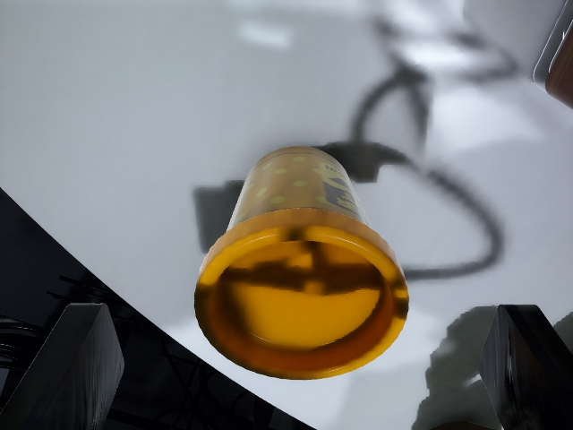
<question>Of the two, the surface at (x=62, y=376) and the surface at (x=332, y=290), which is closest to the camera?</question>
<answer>The surface at (x=62, y=376).</answer>
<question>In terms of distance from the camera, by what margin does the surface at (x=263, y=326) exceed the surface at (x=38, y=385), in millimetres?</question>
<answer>Approx. 44mm.</answer>
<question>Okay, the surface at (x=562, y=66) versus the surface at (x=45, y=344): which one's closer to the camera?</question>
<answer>The surface at (x=45, y=344).</answer>
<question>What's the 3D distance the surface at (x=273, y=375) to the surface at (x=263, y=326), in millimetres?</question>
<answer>Approx. 13mm.</answer>
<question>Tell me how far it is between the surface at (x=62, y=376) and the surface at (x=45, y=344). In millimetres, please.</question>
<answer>Approx. 9mm.</answer>
